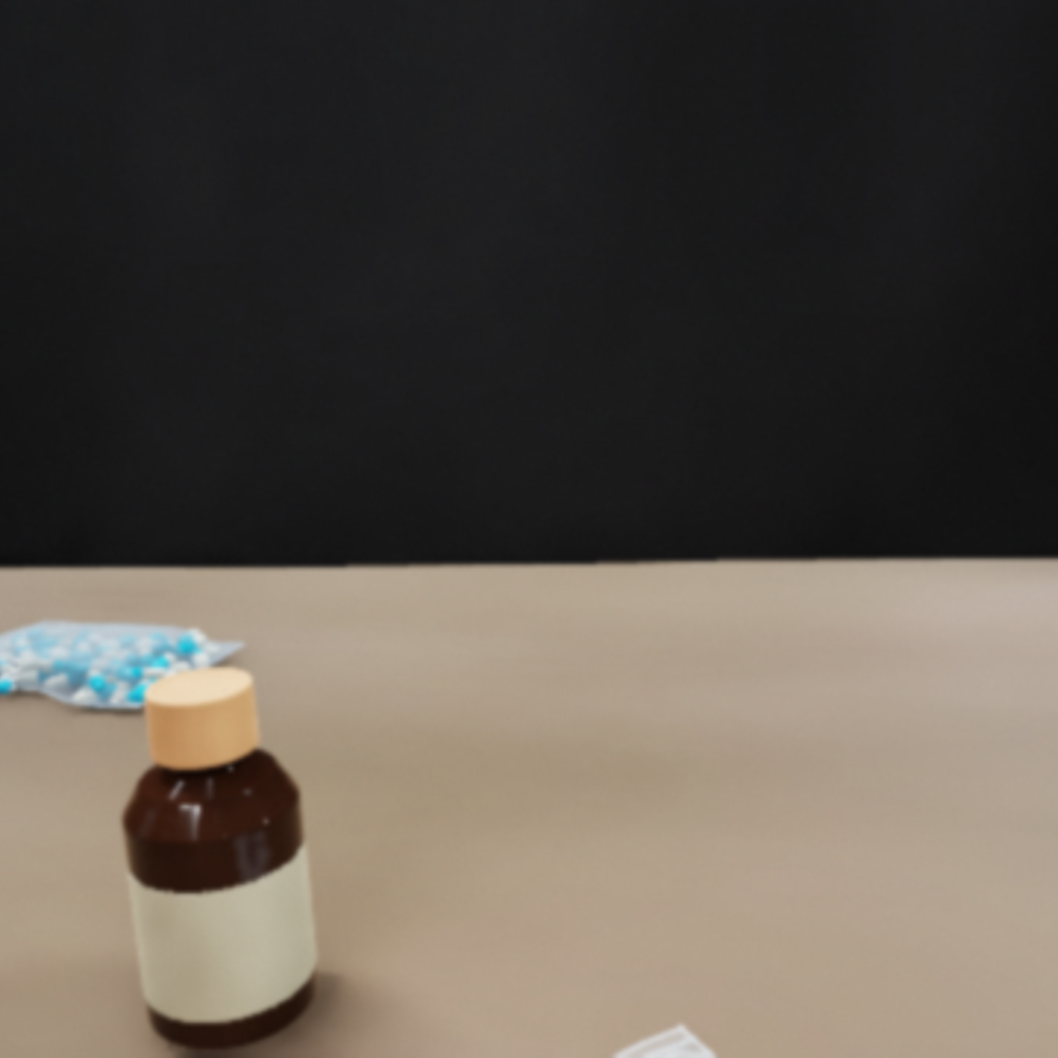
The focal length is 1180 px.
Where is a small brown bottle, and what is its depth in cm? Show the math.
Pixel: (227, 889)
Edge pixels: (205, 767), (238, 1045)
Size in pixels = sqrt((238 - 205)**2 + (1045 - 767)**2) = 280 px
Real size ~ 7.0 cm
Distance from the camera = focal length * real size / size in pixels = 1180 * 7.0 / 280 = 29.5 cm
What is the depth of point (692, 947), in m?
0.329
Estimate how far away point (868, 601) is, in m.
0.637
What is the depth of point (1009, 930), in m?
0.330
